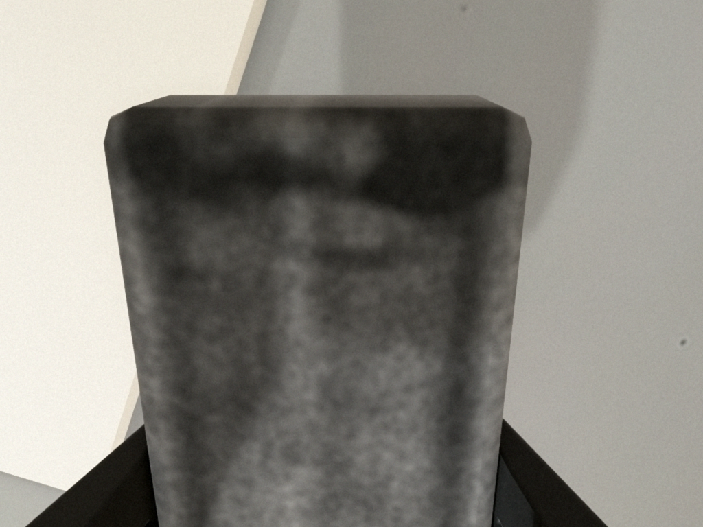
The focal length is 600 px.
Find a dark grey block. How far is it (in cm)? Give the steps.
Position in the image: (331, 314)
Opposite edges: (127, 310), (514, 310)
Span in the image = 514 - 127 = 387 px
Physical span ≈ 4.5 cm
Distance from the camera = focal length * physical span / span in the image = 600 * 4.5 / 387 = 7.0 cm
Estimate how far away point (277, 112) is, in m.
0.063
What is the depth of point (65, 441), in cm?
14.9
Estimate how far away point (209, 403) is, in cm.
7.4
